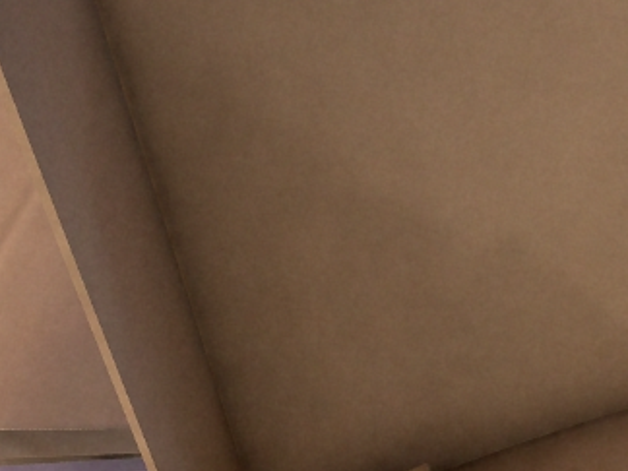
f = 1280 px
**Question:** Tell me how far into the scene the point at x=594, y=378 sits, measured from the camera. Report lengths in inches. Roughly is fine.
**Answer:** about 16 in

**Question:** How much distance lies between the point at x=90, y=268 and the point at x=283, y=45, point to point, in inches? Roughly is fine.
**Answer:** about 4 in

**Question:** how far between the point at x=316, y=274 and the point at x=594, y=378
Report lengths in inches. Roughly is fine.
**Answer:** about 4 in

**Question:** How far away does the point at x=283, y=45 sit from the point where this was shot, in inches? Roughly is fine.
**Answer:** about 13 in

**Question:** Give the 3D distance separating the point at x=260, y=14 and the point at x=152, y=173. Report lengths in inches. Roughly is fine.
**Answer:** about 2 in

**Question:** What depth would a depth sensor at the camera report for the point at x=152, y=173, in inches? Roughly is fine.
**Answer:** about 13 in

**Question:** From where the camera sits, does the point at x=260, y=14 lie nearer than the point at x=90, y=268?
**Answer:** no

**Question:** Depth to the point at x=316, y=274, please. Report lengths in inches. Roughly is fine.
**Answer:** about 14 in

